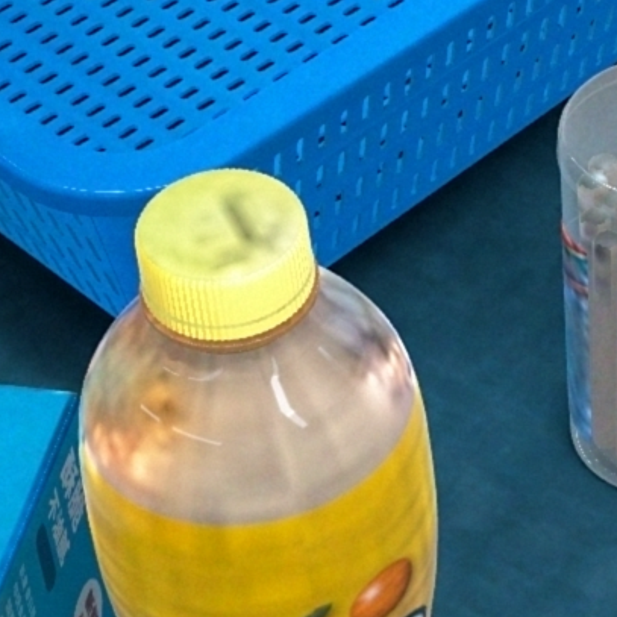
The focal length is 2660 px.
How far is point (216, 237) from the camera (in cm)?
45.9
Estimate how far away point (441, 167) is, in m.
0.769
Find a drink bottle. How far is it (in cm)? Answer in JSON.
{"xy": [235, 461], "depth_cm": 46.8}
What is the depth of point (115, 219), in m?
0.671
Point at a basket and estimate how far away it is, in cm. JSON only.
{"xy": [37, 172], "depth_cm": 63.9}
